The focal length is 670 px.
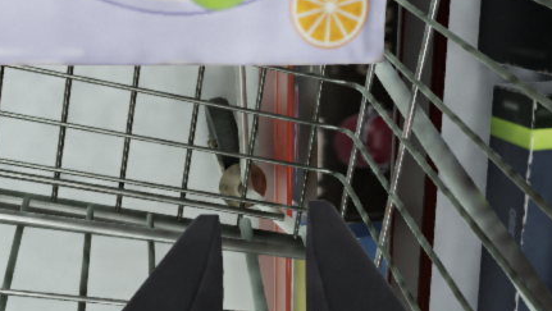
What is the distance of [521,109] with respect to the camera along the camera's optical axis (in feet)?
1.171

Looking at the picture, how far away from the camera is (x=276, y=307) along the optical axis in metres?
0.763

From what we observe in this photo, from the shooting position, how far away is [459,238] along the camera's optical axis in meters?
0.403

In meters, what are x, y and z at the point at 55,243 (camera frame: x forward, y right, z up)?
(0.793, -0.260, -0.104)

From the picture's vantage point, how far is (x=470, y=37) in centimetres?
37.1

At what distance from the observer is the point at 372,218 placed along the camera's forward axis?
25.51 inches

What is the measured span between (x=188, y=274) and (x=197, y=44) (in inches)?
3.32

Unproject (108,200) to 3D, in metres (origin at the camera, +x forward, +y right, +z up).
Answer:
(0.796, -0.199, -0.053)

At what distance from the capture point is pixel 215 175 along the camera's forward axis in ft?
2.699

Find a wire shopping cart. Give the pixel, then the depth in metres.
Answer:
(236, 175), 0.697 metres

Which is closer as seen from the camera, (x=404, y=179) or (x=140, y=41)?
(x=140, y=41)

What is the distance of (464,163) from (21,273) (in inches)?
23.17

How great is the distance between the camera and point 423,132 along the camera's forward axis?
0.913 feet

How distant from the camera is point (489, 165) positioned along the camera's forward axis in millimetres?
391

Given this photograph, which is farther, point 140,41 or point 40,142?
point 40,142

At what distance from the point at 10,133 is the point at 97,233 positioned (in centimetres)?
52.0

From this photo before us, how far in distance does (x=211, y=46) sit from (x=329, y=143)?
47.2cm

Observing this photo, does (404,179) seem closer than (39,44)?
No
